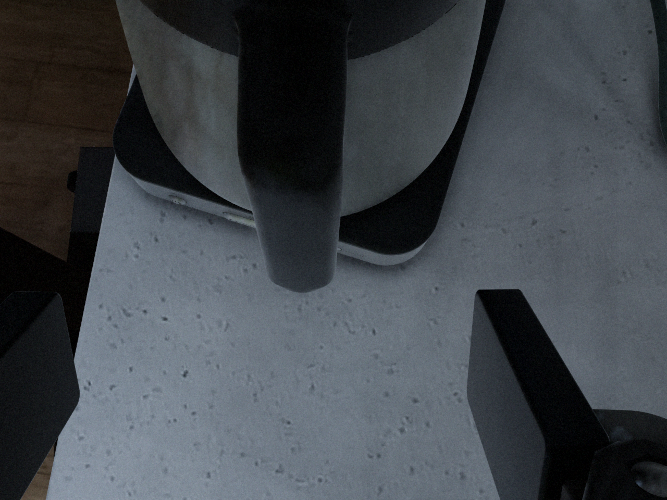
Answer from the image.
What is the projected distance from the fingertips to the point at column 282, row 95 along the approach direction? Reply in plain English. It's 5.8cm.
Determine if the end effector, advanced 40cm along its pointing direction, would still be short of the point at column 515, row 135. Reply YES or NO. NO
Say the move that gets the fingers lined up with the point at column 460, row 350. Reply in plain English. Shift 7.8cm to the right and 13.1cm down.
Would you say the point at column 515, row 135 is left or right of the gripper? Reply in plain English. Right!
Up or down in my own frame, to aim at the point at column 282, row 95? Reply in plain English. Up.
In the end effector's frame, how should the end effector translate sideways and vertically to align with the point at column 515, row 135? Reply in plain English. Shift 11.5cm to the right and 3.2cm down.
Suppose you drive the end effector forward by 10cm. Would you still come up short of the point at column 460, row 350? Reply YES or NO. YES
